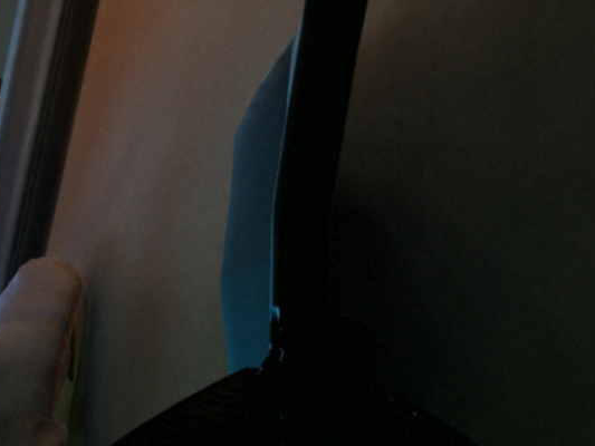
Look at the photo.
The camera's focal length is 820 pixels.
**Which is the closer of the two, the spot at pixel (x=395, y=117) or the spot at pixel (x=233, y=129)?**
I'd say the spot at pixel (x=395, y=117).

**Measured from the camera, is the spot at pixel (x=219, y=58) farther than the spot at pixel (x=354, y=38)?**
Yes.

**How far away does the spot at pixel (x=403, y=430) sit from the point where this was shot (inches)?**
The camera is 5.4 inches from the spot at pixel (x=403, y=430).

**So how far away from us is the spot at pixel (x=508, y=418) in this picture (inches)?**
Maybe 7.5 inches.

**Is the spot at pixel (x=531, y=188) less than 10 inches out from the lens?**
Yes.

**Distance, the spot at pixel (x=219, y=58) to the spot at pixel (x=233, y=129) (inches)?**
The distance is about 2.1 inches.

